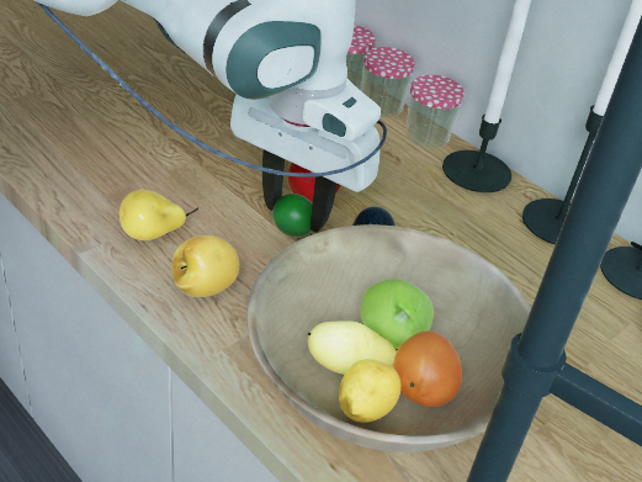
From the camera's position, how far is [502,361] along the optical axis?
92.8 centimetres

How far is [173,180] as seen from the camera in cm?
123.1

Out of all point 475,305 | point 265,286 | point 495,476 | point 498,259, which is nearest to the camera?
point 495,476

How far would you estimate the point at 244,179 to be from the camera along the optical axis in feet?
4.11

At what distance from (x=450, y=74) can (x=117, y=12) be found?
2.209 ft

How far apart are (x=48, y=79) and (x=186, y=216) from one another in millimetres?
428

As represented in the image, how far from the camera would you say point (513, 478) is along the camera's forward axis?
89.3 centimetres

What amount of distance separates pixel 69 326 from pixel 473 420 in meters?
0.72

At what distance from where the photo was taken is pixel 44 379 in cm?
155.6

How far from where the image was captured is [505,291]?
960 mm

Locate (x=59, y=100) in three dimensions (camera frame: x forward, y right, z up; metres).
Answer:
(1.362, -0.425, 0.228)

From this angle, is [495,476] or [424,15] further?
[424,15]

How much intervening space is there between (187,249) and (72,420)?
67.7 cm

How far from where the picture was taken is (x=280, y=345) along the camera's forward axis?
3.034 feet

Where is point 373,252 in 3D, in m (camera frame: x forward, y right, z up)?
(1.020, 0.065, -0.014)

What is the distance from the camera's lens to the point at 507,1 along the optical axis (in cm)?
123.0

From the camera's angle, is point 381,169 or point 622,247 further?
point 381,169
